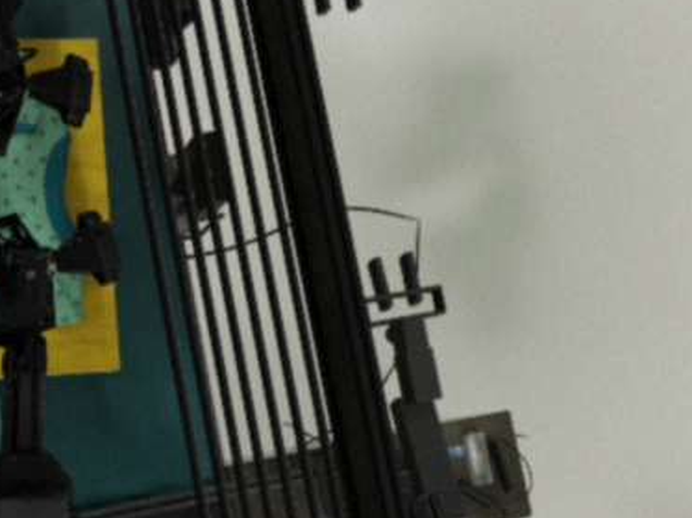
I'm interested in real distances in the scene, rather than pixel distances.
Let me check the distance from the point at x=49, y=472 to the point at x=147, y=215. It's about 0.57 meters.
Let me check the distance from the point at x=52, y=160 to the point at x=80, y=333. It's about 0.24 meters.
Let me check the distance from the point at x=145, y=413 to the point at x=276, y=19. It's about 0.74 meters.
